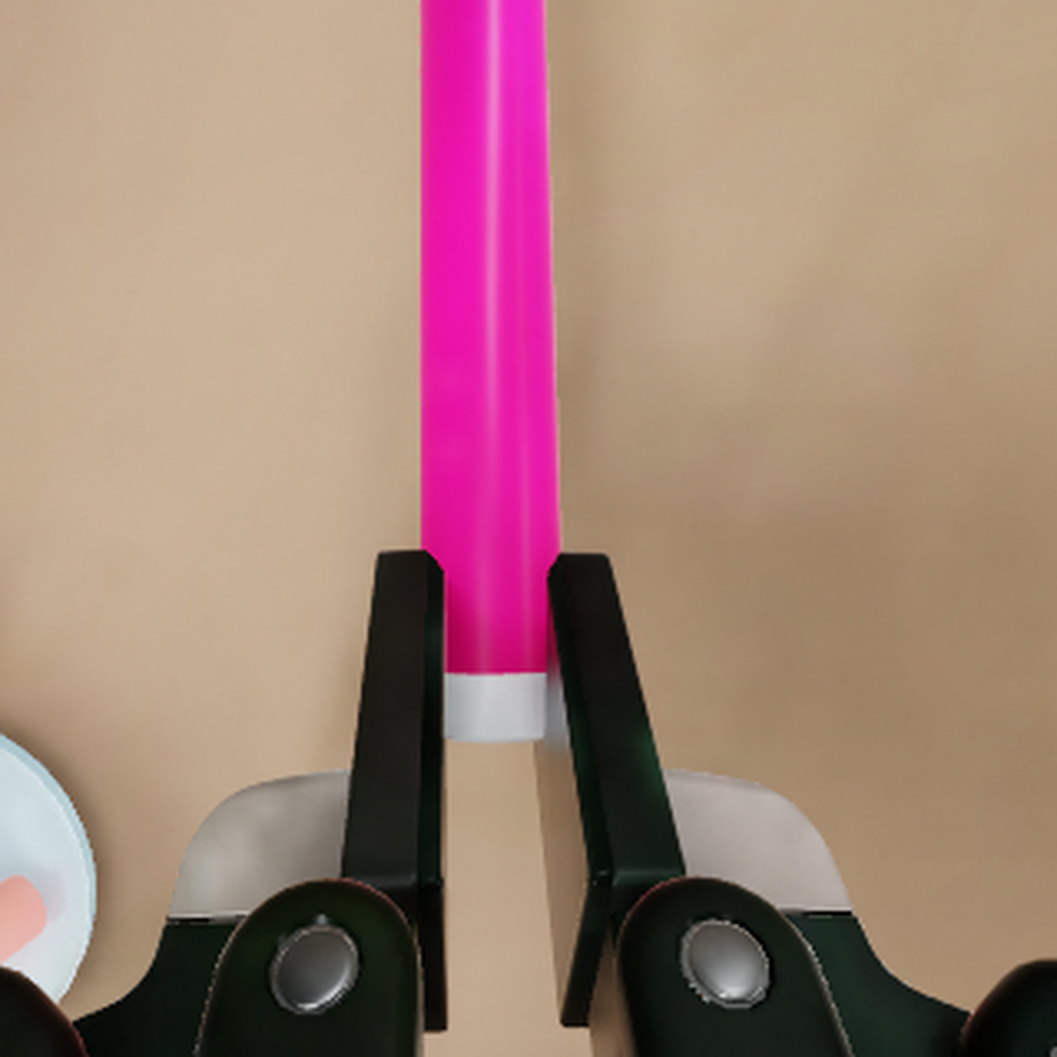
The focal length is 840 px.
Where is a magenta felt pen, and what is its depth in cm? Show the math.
Location: (505, 458)
Endpoints: (420, 303), (552, 303)
Apparent size = 552 - 420 = 132 px
Real size ~ 1.4 cm
Depth = focal length * real size / apparent size = 840 * 1.4 / 132 = 8.9 cm
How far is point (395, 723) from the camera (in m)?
0.067
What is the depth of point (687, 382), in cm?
18.3
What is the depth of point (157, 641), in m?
0.185
